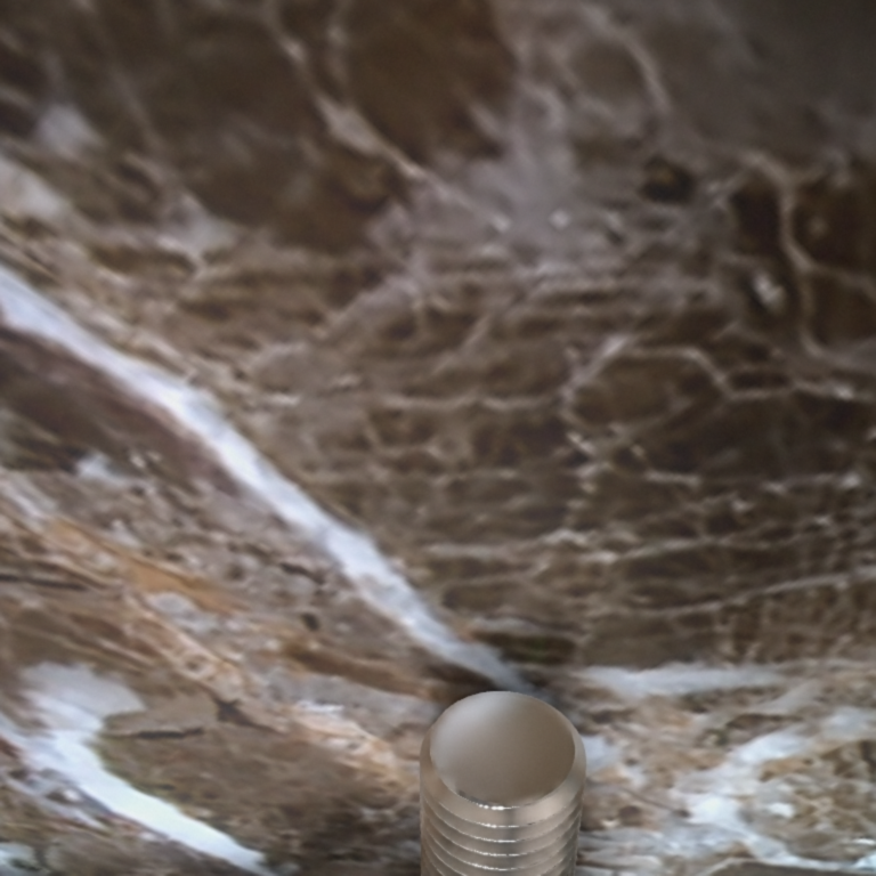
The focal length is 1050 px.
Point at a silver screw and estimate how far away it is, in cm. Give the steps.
Pixel: (512, 802)
Opposite edges: (419, 783), (585, 783)
Size in the image = 585 - 419 = 166 px
Real size: about 1.5 cm
Distance from the camera = focal length * real size / size in the image = 1050 * 1.5 / 166 = 9.5 cm
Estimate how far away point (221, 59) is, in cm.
6.4
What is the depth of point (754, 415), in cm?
8.4
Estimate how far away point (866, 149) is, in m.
0.070
